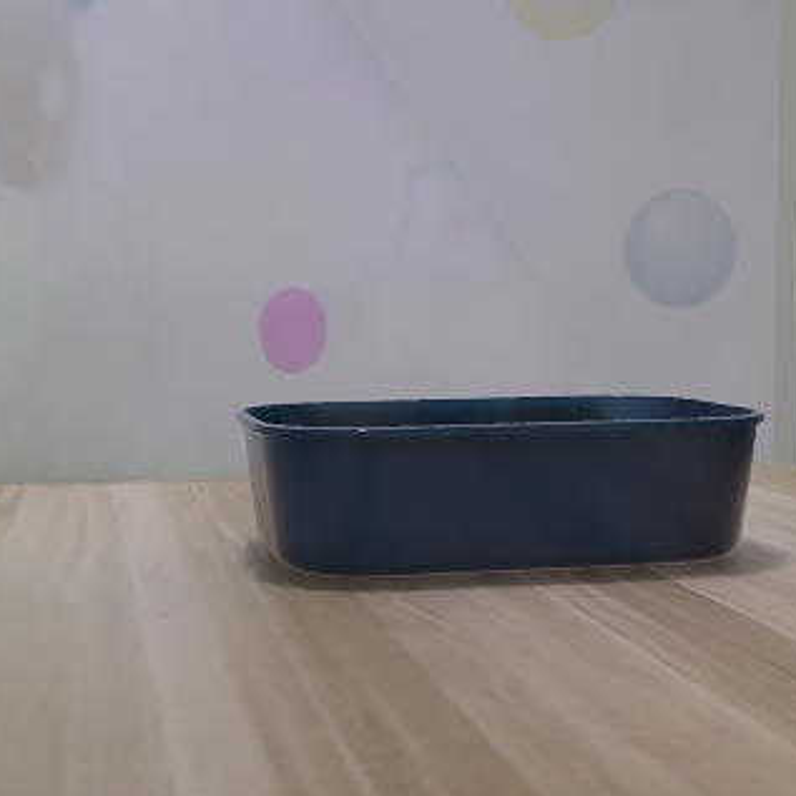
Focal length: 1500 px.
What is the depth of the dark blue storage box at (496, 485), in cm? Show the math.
True size ~ 22.5 cm
Edges: (251, 492), (750, 479)
Size in pixels = sqrt((750 - 251)**2 + (492 - 479)**2) = 499 px
Depth = focal length * true size / size in pixels = 1500 * 22.5 / 499 = 67.6 cm
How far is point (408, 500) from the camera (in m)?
0.642
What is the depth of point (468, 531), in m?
0.650
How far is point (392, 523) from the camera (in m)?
0.644
